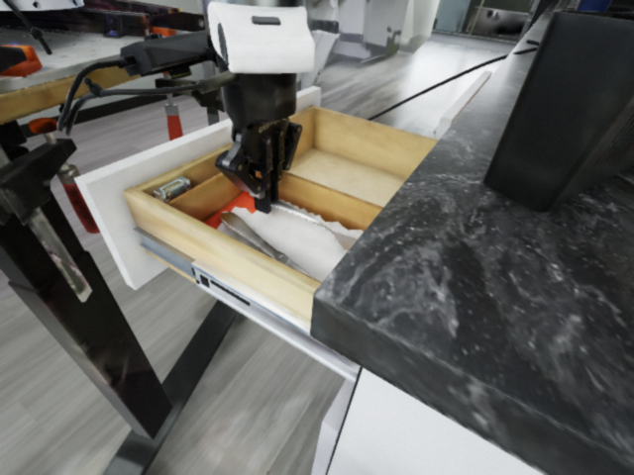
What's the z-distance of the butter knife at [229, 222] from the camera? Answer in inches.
15.7 in

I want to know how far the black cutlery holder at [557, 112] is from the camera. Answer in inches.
7.5 in

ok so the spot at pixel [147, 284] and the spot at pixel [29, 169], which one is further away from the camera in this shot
the spot at pixel [147, 284]

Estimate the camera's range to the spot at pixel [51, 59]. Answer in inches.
12.9 in

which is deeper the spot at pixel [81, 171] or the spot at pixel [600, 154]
the spot at pixel [81, 171]

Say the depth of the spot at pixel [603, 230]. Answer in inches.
8.3 in

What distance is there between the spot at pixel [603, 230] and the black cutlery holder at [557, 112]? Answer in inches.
3.5 in

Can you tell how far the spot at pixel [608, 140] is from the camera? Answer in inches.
7.7 in

